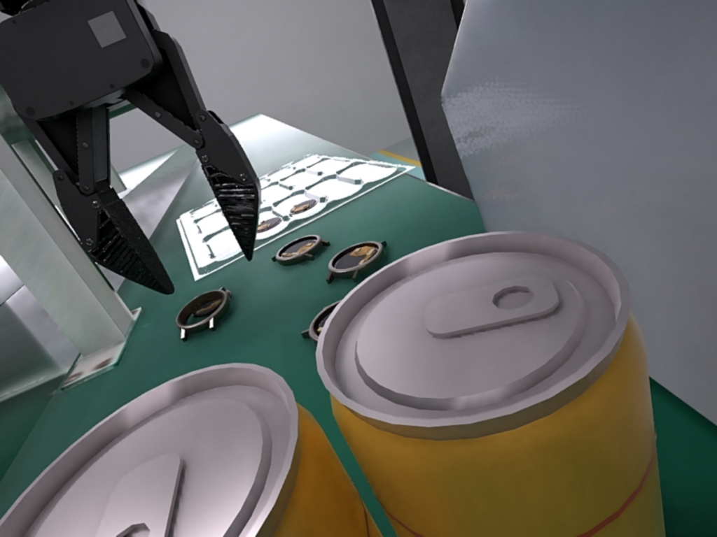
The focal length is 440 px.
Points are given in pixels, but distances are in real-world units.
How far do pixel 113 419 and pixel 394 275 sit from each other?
67 millimetres

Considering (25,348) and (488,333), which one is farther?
(25,348)

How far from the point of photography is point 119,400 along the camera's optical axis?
28.9 cm

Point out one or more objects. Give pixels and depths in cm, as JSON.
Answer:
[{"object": "yellow drink can", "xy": [530, 359], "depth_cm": 6.5}, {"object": "metal ring", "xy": [184, 314], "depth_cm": 35.4}, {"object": "clear plastic tray", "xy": [349, 176], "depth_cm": 55.3}]

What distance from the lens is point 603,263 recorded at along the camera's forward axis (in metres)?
0.075

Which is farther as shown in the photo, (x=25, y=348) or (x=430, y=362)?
(x=25, y=348)

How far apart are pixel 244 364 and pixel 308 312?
0.690ft

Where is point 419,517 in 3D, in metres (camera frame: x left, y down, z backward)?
(-0.010, 0.040, -0.070)

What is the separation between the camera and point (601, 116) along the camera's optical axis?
0.116 metres

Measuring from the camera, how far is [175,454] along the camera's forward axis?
0.074 m

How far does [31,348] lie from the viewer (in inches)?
17.73

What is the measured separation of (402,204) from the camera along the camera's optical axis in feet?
1.364

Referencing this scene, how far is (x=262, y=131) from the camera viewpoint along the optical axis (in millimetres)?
1741

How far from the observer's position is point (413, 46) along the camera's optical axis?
76.5 centimetres

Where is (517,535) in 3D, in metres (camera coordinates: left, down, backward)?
(-0.023, 0.039, -0.064)

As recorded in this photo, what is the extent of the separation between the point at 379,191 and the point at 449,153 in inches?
16.47

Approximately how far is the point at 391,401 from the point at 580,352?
1.16 inches

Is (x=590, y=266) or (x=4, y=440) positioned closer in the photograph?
(x=590, y=266)
